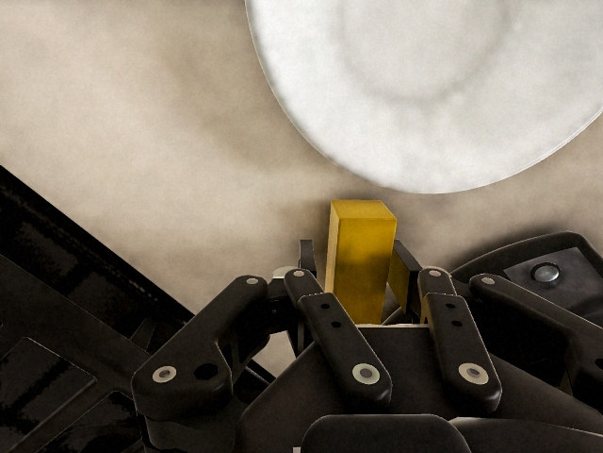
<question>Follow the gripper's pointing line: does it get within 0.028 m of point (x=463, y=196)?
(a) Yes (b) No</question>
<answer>b</answer>
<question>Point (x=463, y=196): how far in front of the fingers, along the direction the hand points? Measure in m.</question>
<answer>0.008 m.</answer>
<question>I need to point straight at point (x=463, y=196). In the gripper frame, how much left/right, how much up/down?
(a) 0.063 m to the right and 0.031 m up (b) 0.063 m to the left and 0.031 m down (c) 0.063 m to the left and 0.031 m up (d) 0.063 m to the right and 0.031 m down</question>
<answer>a</answer>
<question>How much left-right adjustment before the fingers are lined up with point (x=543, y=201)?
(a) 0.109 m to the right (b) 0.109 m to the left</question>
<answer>a</answer>
